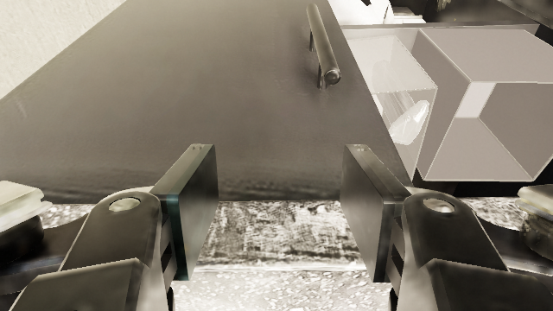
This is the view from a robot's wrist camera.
The estimated depth of pixel (43,145) from the camera is 21.1 cm.
The range from the camera to pixel (200,294) is 13.8 cm.
Checking pixel (220,142) against pixel (202,277), the one with less depth is pixel (202,277).
